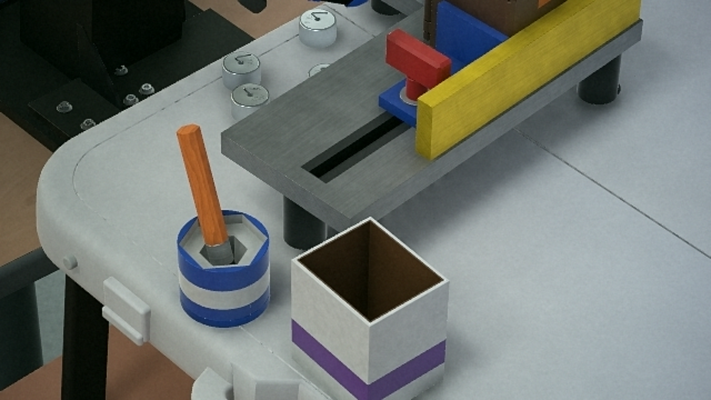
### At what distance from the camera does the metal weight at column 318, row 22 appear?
1.49 m.

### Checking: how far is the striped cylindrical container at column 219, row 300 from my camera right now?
1.28 m.

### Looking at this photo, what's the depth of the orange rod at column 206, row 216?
1.28 m.

